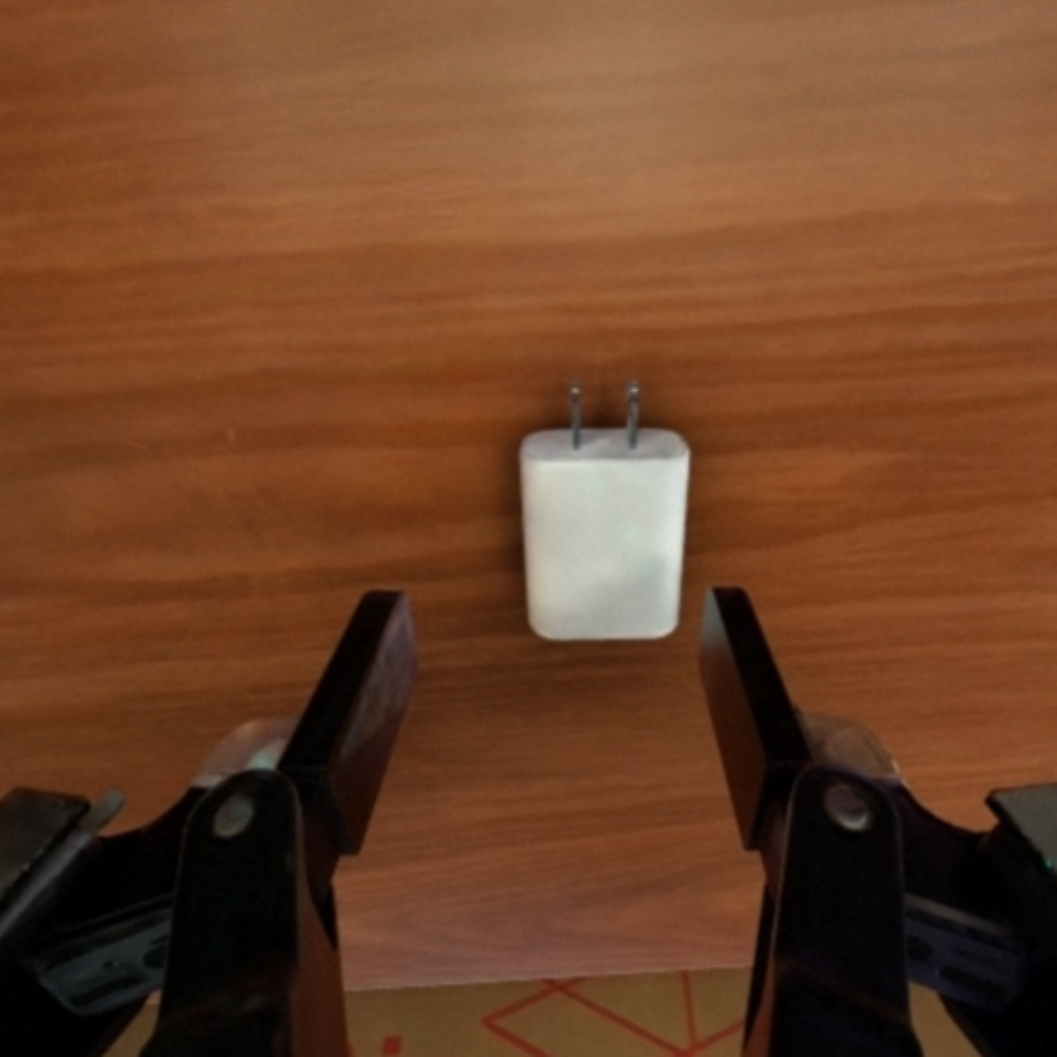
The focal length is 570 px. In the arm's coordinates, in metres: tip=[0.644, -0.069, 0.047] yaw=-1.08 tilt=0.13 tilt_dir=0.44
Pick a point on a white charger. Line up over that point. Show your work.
White charger: pixel (627, 510)
Going straight down, the gripper lands at: (557, 561)
Error right in the picture ≈ 0.016 m
Error up in the picture ≈ 0.013 m
Picture right, in the arm's axes = (cos(yaw), sin(yaw)) = (cos(-1.08), sin(-1.08)) = (0.471, -0.882)
Picture up, in the arm's axes = (-sin(yaw), cos(yaw)) = (0.882, 0.471)
Move = error right × picture right + error up × picture up = 0.016 × (0.471, -0.882) + 0.013 × (0.882, 0.471) = (0.019, -0.008) m
New position = tip + move = (0.644, -0.069) + (0.019, -0.008) = (0.663, -0.077) m
Length of the move = √(0.019² + (-0.008)²) = 0.021 m
Lined up before the move (within 0.02 m)? 0.021 ≥ 0.02, so no
